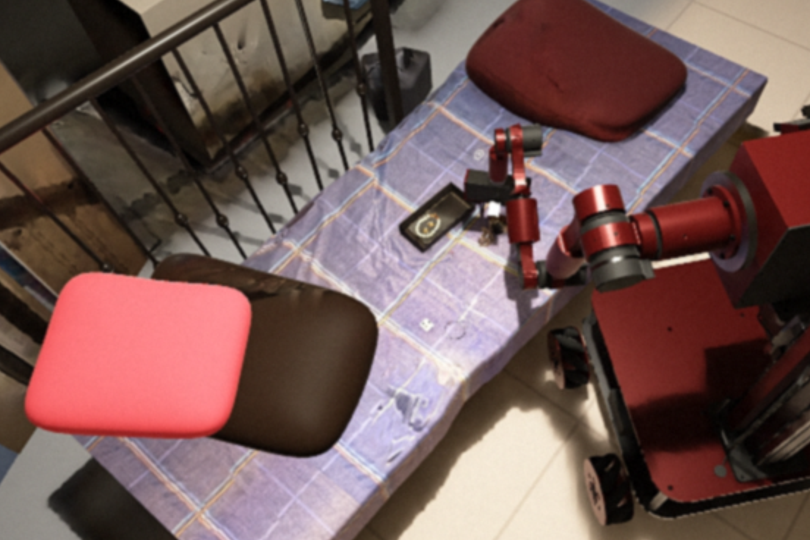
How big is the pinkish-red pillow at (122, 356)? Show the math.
Real size ≈ 42.2 cm
Endpoints: (41, 348), (240, 370)
Size in pixels = sqrt((240 - 41)^2 + (370 - 348)^2) = 200 px
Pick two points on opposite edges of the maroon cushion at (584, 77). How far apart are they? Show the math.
Real size ≈ 56.0 cm
Endpoints: (493, 23), (652, 118)
Size in pixels = sqrt((652 - 493)^2 + (118 - 23)^2) = 185 px
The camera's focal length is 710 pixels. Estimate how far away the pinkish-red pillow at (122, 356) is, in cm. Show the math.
Distance = focal length * real size / size in pixels = 710 * 42.2 / 200 = 149.8 cm
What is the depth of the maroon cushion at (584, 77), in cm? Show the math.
Distance = focal length * real size / size in pixels = 710 * 56.0 / 185 = 214.9 cm
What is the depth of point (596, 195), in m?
1.20
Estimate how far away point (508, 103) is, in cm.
207.4
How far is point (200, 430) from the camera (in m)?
1.40
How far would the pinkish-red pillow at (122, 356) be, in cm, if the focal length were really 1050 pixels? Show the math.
Distance = focal length * real size / size in pixels = 1050 * 42.2 / 200 = 221.6 cm
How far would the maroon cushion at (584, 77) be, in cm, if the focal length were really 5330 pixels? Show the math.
Distance = focal length * real size / size in pixels = 5330 * 56.0 / 185 = 1613.4 cm
